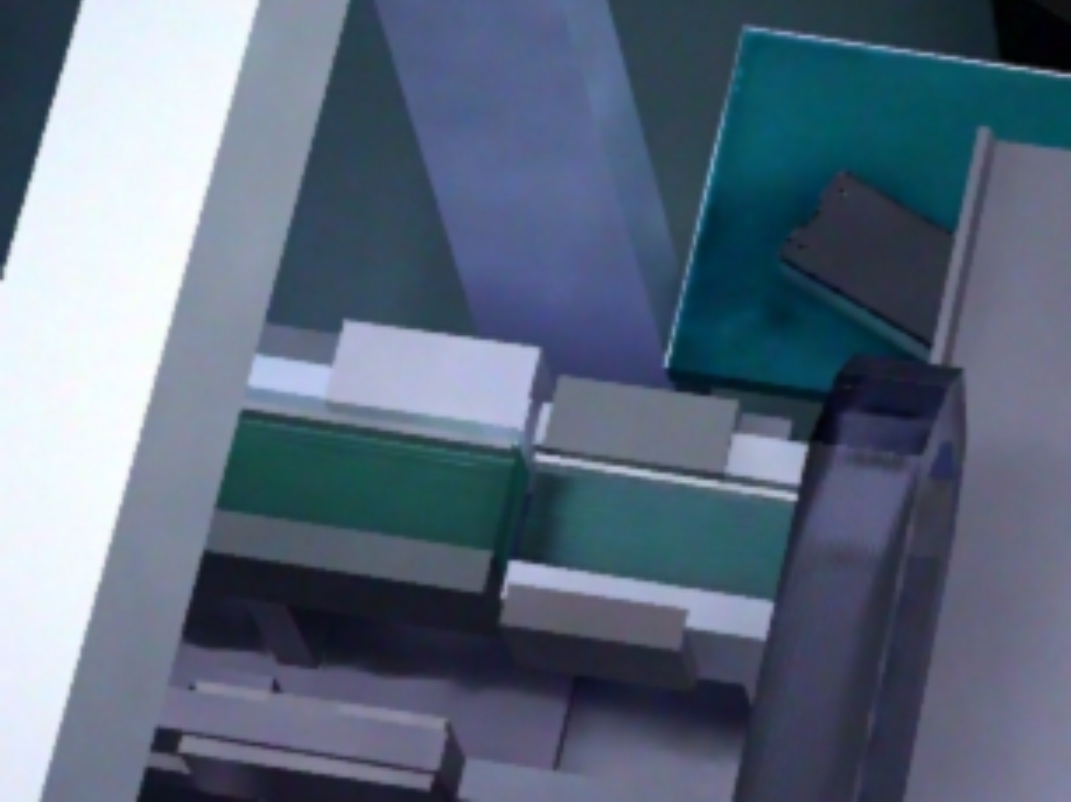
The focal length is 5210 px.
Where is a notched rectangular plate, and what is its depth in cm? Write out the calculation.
Position in the image: (887, 267)
Endpoints: (852, 304), (909, 206)
Span in the image = √((909 - 852)² + (304 - 206)²) = 113 px
Real span ≈ 5.4 cm
Depth = focal length · real span / span in the image = 5210 · 5.4 / 113 = 249.0 cm
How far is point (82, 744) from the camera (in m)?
1.55
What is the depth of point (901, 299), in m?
2.34
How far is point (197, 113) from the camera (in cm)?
160.9
